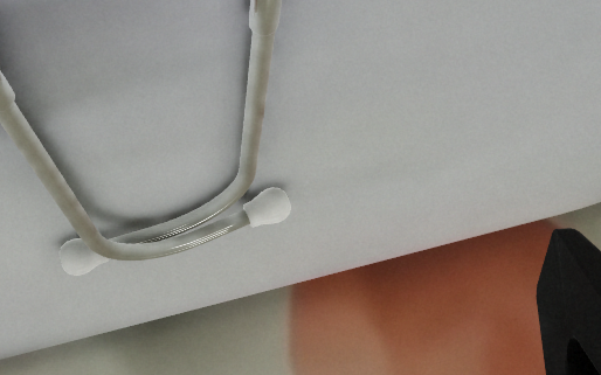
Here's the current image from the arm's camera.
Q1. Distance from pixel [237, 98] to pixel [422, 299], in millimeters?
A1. 219

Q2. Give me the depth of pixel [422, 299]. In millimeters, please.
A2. 426

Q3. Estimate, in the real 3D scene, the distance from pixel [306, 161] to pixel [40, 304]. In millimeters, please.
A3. 113

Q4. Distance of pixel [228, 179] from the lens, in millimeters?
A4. 275

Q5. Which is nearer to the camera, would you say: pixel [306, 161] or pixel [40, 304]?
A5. pixel [306, 161]

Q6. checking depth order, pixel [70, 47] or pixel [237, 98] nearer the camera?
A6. pixel [70, 47]

